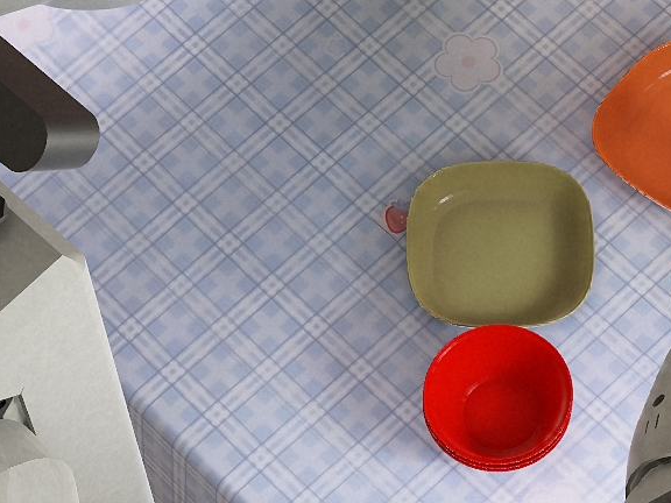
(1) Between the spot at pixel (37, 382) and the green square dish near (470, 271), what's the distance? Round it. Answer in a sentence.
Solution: I'd say 3 feet.
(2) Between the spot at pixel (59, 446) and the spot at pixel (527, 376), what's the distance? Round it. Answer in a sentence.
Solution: I'd say 2 feet.
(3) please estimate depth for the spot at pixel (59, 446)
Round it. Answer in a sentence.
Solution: The depth is 5 feet.
